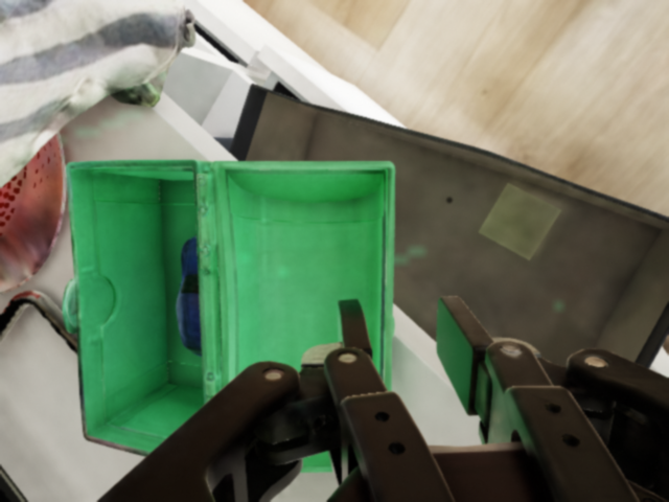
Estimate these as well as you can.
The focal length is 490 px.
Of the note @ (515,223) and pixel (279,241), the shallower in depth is pixel (279,241).
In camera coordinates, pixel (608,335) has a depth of 372mm.
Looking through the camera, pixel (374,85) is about 847mm away.
